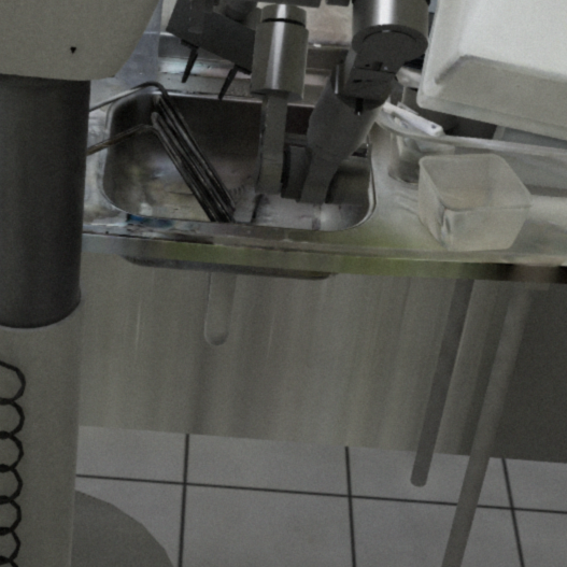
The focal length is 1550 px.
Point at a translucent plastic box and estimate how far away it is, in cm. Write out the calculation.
Location: (462, 216)
Endpoints: (418, 202), (534, 202)
Apparent size = 534 − 418 = 116 px
Actual size ≈ 17.0 cm
Depth = focal length × actual size ÷ apparent size = 1550 × 17.0 ÷ 116 = 227.2 cm
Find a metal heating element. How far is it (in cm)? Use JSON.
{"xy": [197, 160], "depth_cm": 238.0}
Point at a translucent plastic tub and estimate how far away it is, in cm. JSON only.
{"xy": [525, 123], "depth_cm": 229.0}
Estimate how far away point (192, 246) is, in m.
2.156
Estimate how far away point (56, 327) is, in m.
1.935
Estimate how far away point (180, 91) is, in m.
2.500
